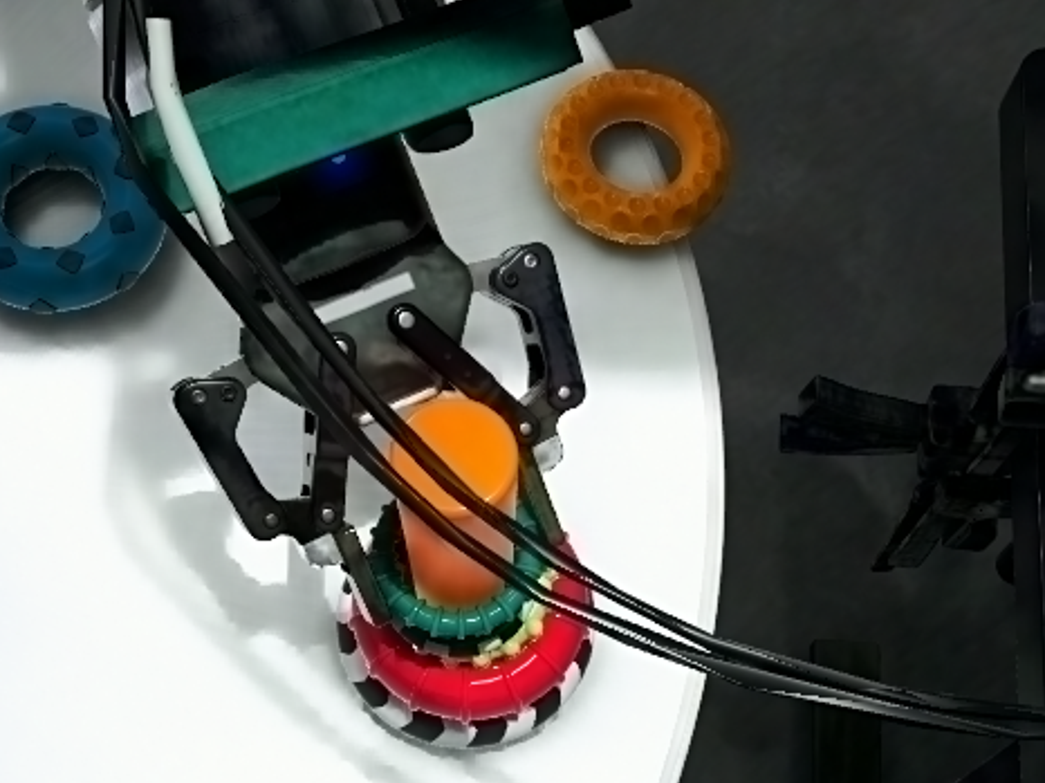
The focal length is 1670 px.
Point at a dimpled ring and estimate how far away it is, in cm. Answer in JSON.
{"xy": [604, 95], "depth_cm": 76.1}
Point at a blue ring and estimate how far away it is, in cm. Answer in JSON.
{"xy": [133, 218], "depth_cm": 71.4}
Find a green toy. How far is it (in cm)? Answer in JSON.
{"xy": [498, 606], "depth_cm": 59.6}
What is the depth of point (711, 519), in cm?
72.6
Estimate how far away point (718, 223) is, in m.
1.99
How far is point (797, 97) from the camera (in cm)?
205.4
